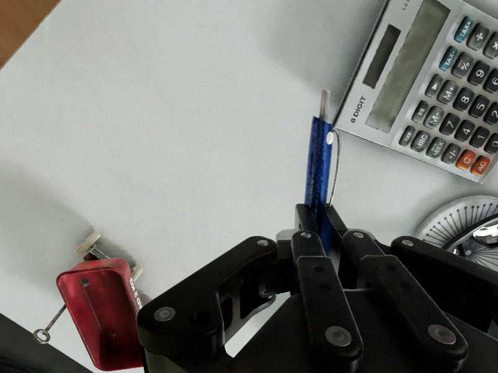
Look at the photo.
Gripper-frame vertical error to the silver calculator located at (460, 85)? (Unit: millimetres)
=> You'd move 69 millimetres up.
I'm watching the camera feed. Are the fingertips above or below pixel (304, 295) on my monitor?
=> The fingertips appear above pixel (304, 295) in the shot.
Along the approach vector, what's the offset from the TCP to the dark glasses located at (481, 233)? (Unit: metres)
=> That'd be 0.072 metres.
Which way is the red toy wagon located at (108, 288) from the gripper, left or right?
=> Hmm, left.
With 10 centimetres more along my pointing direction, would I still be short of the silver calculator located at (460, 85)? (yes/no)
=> no
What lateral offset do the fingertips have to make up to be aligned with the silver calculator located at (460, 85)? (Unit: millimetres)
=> Looks like 110 millimetres to the right.
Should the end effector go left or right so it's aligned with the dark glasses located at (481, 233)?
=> Looks like right.
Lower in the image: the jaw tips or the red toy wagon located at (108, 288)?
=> In the image, the red toy wagon located at (108, 288) appears lower than the jaw tips.
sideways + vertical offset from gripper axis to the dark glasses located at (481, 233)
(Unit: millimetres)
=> Move 161 millimetres to the right and 51 millimetres down.
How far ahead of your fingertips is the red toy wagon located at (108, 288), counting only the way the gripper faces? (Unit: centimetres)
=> 5.1 centimetres or so.
